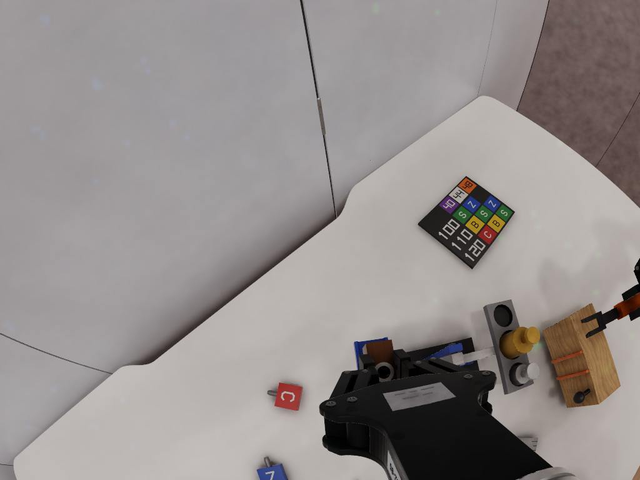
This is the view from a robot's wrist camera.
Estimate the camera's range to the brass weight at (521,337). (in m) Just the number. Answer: 0.202
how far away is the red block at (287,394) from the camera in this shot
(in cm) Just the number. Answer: 27.2
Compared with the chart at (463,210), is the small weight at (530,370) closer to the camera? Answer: Yes
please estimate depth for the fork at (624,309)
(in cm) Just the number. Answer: 15.4
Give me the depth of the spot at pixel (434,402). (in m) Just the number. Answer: 0.109
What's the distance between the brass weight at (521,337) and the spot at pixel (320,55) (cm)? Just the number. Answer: 30.4
